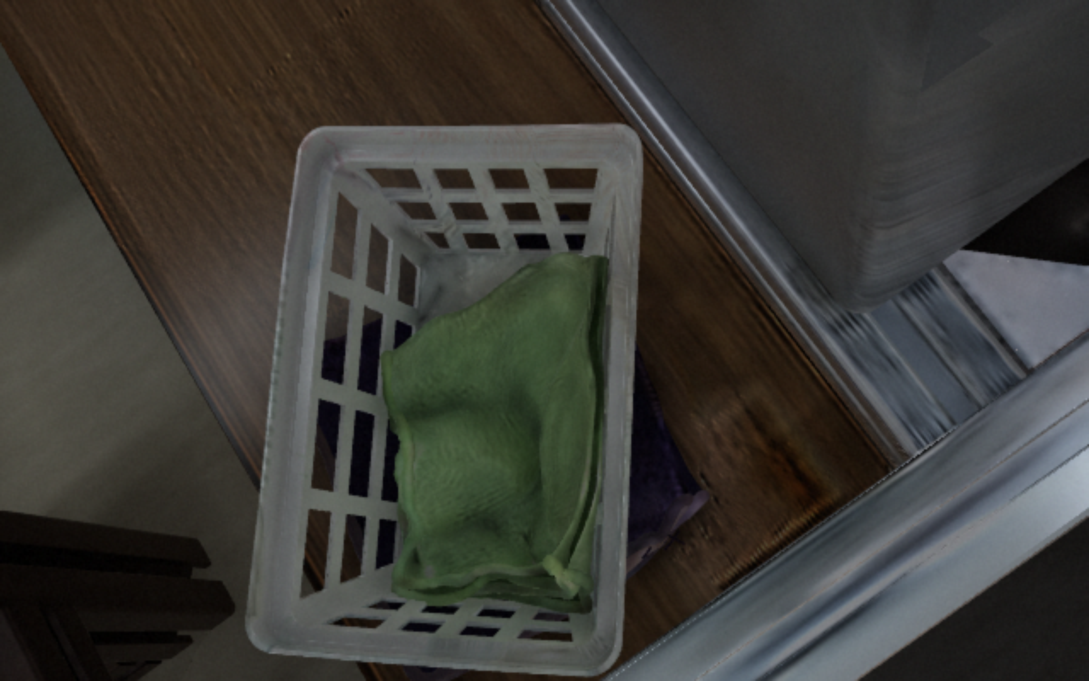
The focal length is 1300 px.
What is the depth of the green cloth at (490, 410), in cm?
40.3
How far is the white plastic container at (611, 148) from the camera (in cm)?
36.0
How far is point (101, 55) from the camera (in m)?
0.48
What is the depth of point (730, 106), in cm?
32.2
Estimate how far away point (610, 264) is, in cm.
37.3
